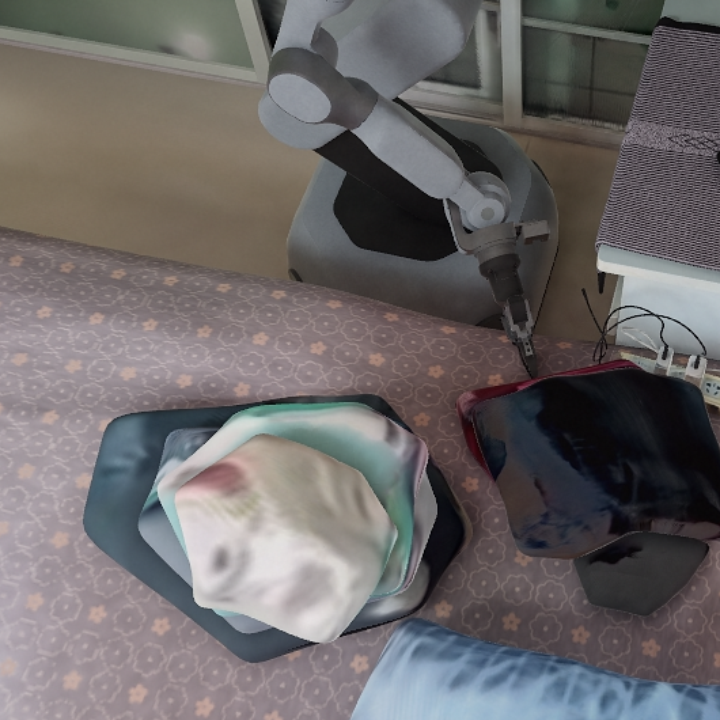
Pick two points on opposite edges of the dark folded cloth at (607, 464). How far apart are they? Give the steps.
True size ≈ 35.9 cm
Opposite edges: (574, 375), (660, 608)
Size in pixels = sqrt((660 - 574)^2 + (608 - 375)^2) = 248 px
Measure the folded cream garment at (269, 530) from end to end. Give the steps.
True size ≈ 27.9 cm
Opposite edges: (175, 501), (385, 567)
Size in pixels = sqrt((385 - 175)^2 + (567 - 501)^2) = 220 px
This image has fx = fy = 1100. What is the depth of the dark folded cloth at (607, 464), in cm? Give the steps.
Distance = focal length * true size / size in pixels = 1100 * 35.9 / 248 = 159.2 cm
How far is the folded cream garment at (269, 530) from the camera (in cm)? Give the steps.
Distance = focal length * true size / size in pixels = 1100 * 27.9 / 220 = 139.5 cm
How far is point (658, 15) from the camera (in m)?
2.264
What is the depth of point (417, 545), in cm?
147.2
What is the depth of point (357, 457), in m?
1.462
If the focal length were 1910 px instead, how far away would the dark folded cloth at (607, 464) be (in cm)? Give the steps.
Distance = focal length * true size / size in pixels = 1910 * 35.9 / 248 = 276.5 cm
